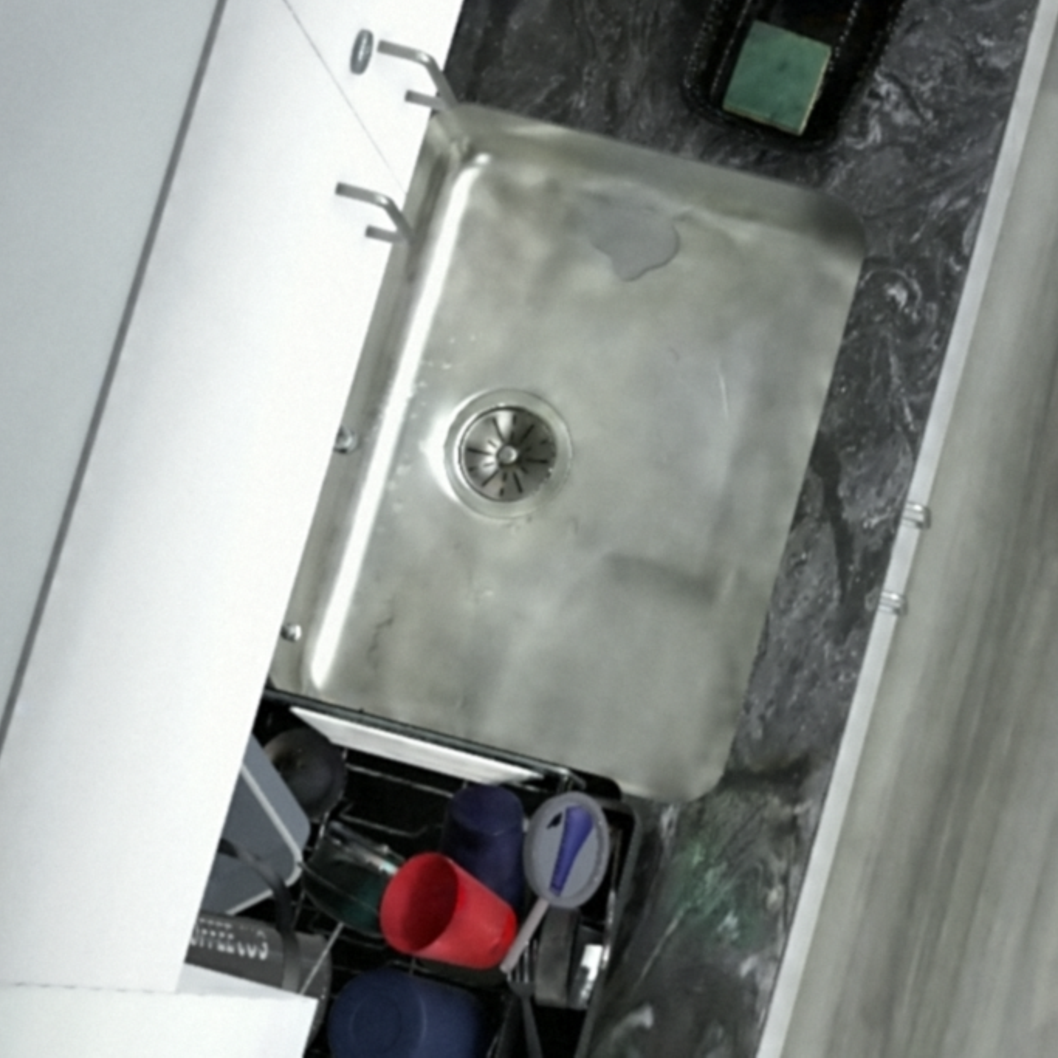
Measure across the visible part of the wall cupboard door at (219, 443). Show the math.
Physical size ≈ 47.1 cm
Edge pixels: (57, 985), (330, 76)
Apparent size = √((330 - 57)² + (985 - 76)²) = 949 px
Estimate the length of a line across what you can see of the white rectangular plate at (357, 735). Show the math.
Physical size ≈ 17.5 cm
Edge pixels: (309, 724), (519, 780)
Apparent size = √((519 - 309)² + (780 - 724)²) = 217 px
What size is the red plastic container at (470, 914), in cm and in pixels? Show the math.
Physical size ≈ 10.3 cm
Edge pixels: (384, 896), (515, 923)
Apparent size = √((515 - 384)² + (923 - 896)²) = 134 px
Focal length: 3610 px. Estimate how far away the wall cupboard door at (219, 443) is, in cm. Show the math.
Depth = focal length × physical size / apparent size = 3610 × 47.1 / 949 = 179.2 cm
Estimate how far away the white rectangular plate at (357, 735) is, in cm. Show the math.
Depth = focal length × physical size / apparent size = 3610 × 17.5 / 217 = 291.1 cm
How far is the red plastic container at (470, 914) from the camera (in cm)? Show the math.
Depth = focal length × physical size / apparent size = 3610 × 10.3 / 134 = 277.5 cm
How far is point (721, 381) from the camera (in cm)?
317.3
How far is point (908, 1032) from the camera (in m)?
3.79
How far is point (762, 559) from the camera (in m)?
3.15
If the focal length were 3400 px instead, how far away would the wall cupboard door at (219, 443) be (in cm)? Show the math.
Depth = focal length × physical size / apparent size = 3400 × 47.1 / 949 = 168.7 cm
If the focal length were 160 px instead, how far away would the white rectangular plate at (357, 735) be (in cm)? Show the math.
Depth = focal length × physical size / apparent size = 160 × 17.5 / 217 = 12.9 cm
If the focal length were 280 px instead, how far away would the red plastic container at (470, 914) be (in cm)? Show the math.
Depth = focal length × physical size / apparent size = 280 × 10.3 / 134 = 21.5 cm
